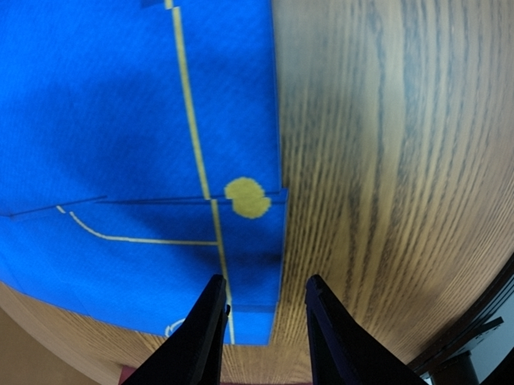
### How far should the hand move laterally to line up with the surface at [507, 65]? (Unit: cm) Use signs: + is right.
11.9

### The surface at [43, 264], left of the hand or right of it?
left

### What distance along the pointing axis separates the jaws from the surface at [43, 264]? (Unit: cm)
1.7

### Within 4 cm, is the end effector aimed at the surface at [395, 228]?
No

